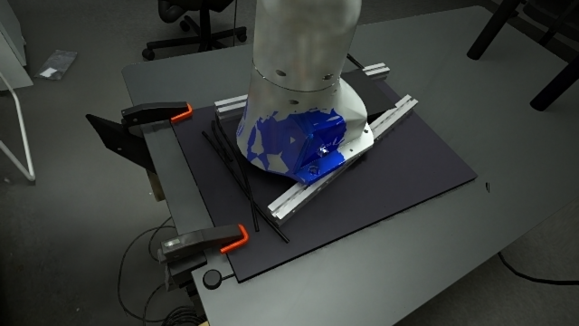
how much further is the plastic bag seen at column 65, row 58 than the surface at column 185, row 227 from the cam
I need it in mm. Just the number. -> 1279
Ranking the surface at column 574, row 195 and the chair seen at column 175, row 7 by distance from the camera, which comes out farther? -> chair seen at column 175, row 7
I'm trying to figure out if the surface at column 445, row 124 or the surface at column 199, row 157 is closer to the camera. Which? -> surface at column 199, row 157
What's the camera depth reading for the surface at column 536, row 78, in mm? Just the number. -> 799
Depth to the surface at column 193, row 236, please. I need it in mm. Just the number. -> 365
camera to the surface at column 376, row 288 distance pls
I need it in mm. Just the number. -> 412
